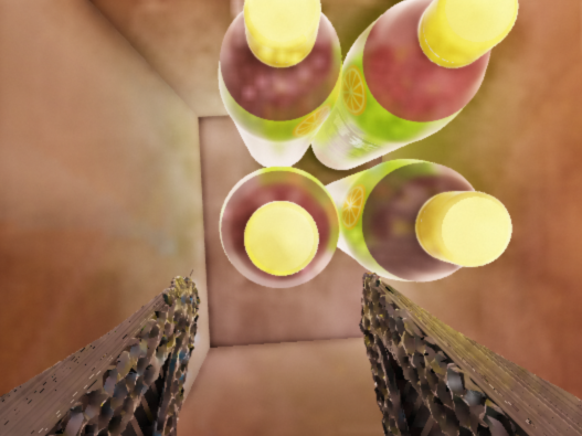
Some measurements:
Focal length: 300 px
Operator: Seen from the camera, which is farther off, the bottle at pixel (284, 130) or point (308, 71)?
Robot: The bottle at pixel (284, 130)
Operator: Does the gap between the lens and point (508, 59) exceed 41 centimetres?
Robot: No
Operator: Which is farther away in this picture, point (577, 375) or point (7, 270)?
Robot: Point (577, 375)
